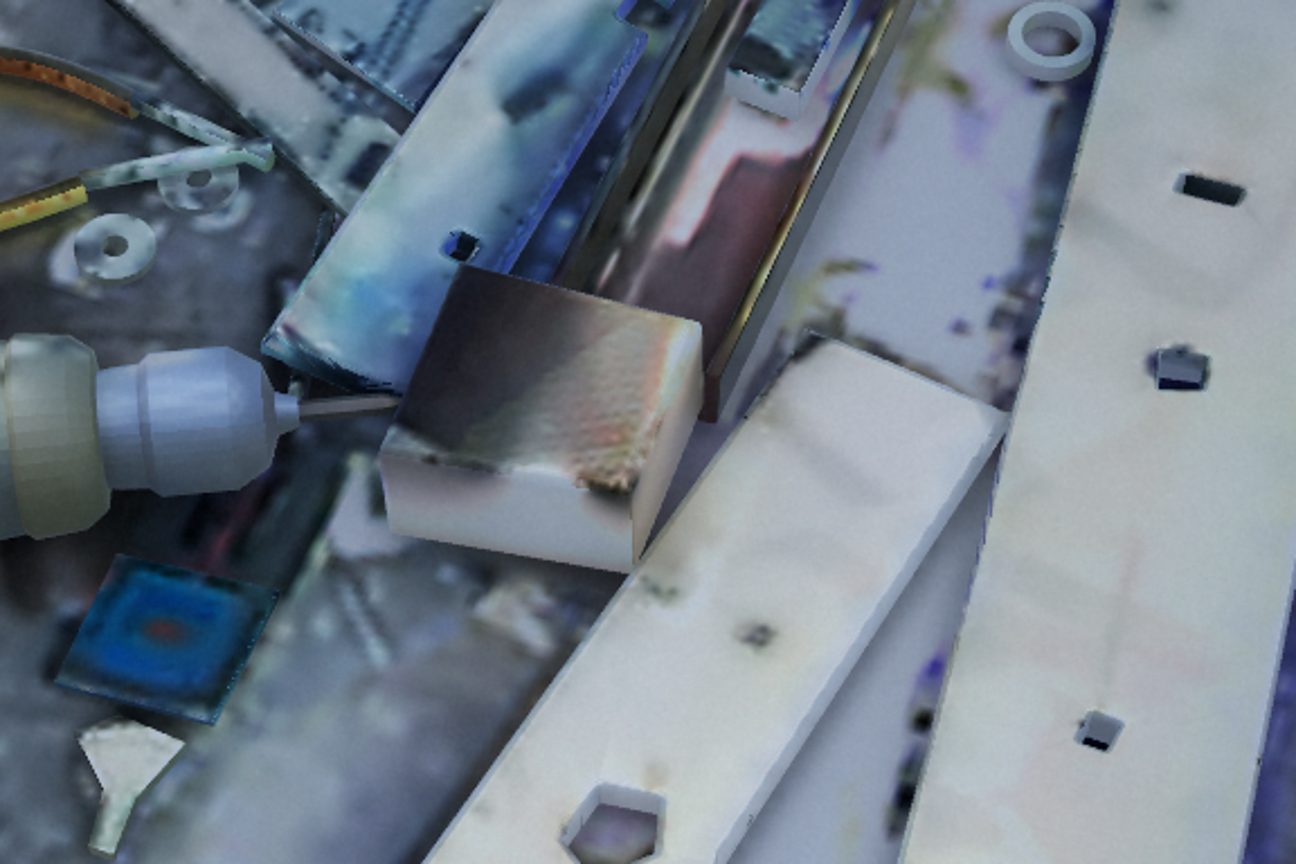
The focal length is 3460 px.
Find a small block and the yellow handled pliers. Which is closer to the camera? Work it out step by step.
Small block: at (469, 455), depth ≈ 91.5 cm
Yellow handled pliers: at (12, 214), depth ≈ 100.8 cm
Comparison: 91.5 < 100.8
Closer: small block
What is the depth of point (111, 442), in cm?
92.2
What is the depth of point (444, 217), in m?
0.994
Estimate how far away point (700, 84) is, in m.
1.031
